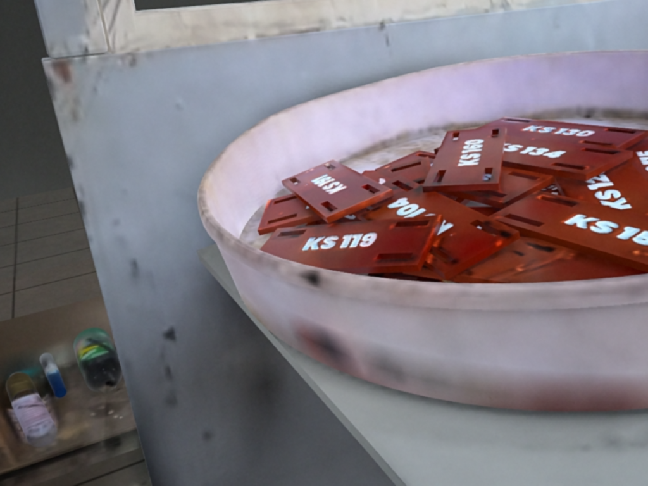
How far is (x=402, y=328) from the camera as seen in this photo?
0.434 ft

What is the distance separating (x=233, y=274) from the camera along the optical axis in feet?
0.609

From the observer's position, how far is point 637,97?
0.280 m

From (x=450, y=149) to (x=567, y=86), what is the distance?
0.315 ft

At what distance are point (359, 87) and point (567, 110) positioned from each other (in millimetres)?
110

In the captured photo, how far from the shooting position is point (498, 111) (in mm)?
317

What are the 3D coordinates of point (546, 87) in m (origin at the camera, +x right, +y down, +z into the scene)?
(0.118, -0.083, 0.304)

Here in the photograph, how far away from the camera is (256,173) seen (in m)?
0.264

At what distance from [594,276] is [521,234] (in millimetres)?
36

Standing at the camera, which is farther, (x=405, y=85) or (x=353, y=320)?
(x=405, y=85)

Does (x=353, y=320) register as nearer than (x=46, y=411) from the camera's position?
Yes

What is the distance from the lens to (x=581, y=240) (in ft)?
0.553

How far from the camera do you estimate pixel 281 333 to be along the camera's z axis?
173mm

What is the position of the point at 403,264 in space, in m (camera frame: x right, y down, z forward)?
(0.024, 0.007, 0.173)

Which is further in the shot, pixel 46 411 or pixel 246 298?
pixel 46 411

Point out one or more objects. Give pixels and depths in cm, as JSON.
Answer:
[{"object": "green bottle", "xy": [91, 355], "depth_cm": 105.8}]

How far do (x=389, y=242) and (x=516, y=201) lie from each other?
0.052 m

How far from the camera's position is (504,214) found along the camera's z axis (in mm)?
194
